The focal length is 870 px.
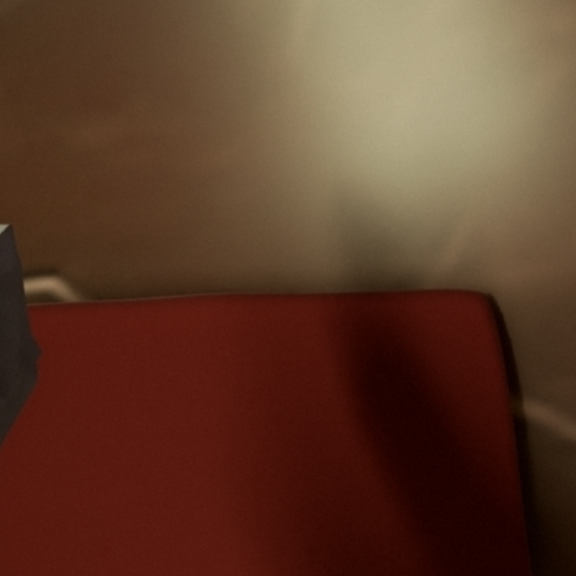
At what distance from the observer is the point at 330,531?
149 mm

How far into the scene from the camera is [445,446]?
0.14 m

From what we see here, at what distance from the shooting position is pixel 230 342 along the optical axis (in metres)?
0.15

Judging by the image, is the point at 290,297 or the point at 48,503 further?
the point at 48,503

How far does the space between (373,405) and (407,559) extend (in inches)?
1.07

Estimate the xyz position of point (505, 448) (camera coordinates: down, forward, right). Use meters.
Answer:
(0.025, 0.136, 0.034)

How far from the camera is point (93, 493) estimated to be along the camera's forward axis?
0.16 meters

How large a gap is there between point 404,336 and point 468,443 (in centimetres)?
2.0

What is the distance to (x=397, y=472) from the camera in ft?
0.47

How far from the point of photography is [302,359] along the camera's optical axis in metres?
0.14

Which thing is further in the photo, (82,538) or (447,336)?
(82,538)

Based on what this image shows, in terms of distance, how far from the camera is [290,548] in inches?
5.98

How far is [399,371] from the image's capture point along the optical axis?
140 mm

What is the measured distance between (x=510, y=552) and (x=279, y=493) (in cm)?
3.9

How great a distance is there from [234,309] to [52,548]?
6.2cm

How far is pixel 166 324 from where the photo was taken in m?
0.15

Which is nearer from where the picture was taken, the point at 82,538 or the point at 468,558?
the point at 468,558

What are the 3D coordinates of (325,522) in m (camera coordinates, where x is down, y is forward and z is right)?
(0.040, 0.149, 0.006)

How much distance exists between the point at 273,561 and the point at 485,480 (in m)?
0.04

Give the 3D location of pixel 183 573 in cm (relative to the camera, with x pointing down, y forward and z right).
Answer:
(5.2, 16.0, -1.9)

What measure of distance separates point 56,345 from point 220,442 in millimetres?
34
